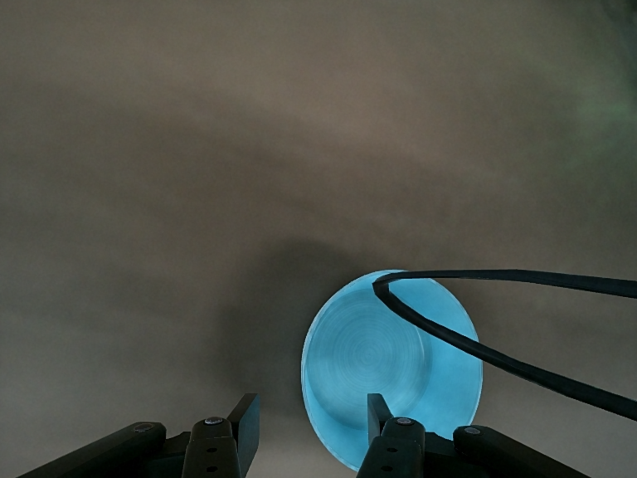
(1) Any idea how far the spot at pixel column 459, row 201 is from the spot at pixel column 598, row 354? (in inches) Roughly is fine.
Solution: 8 in.
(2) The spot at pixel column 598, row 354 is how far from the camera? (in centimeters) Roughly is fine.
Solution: 31 cm.
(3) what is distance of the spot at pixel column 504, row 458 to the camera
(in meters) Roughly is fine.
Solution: 0.08 m.
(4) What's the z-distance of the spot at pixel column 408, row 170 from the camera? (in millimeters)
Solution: 283 mm.
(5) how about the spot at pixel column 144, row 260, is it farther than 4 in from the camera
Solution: Yes.
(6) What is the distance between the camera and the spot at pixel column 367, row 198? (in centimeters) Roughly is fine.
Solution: 27 cm.
